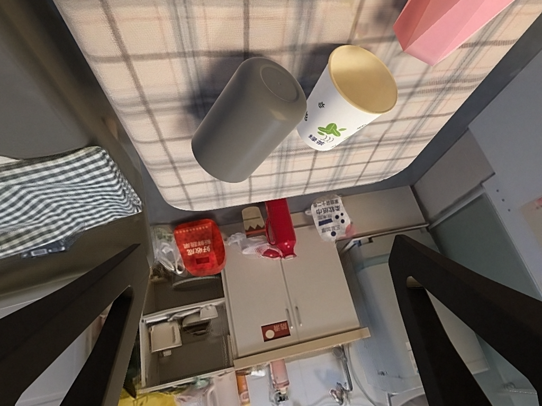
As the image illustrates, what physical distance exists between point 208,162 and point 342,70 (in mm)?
158

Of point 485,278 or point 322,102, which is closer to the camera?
point 485,278

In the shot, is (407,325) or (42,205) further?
(42,205)

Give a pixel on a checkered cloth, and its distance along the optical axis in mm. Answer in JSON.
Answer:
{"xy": [77, 199], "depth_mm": 757}

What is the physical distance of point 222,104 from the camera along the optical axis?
0.268 meters

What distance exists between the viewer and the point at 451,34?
0.227m

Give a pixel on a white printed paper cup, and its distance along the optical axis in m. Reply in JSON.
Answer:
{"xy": [353, 71], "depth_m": 0.310}

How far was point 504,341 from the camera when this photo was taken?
0.063 meters

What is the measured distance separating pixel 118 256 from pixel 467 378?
0.108 meters

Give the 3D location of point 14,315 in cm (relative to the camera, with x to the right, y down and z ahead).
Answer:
(-5.5, 2.4, 6.7)

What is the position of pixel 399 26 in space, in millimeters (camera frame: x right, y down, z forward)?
(103, -141, 252)

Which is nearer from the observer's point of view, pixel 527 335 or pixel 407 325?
pixel 527 335

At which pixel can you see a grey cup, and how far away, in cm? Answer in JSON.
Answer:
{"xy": [247, 125], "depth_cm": 25.9}

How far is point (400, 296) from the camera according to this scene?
10.7 centimetres

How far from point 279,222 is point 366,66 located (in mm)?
1371

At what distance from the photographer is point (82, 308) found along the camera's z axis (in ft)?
0.251

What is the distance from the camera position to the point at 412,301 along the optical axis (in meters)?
0.100

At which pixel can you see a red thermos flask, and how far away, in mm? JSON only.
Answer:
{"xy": [281, 224], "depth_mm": 1648}

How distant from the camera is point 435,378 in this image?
8.8 centimetres

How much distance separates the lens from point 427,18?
22.6 centimetres
